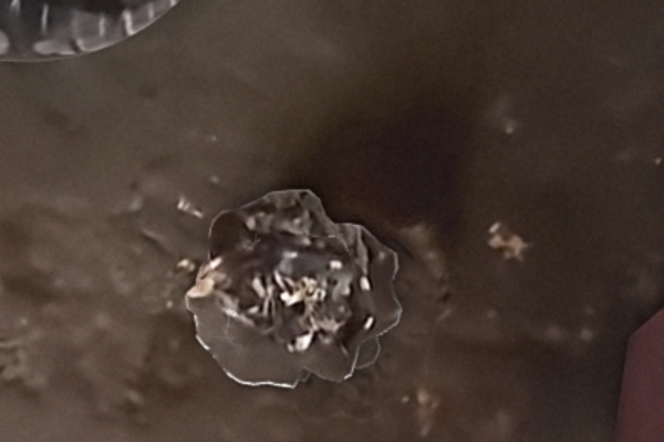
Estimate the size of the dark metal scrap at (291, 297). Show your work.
Physical size ≈ 11.1 cm
Edges: (209, 243), (377, 355)
Apparent size = √((377 - 209)² + (355 - 243)²) = 202 px
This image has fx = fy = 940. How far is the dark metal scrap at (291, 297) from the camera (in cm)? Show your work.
Distance from the camera = focal length × physical size / apparent size = 940 × 11.1 / 202 = 51.7 cm
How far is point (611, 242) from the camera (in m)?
0.535
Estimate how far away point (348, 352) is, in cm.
50.2
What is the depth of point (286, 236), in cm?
50.8
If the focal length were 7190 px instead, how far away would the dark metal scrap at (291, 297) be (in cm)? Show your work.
Distance from the camera = focal length × physical size / apparent size = 7190 × 11.1 / 202 = 395.1 cm
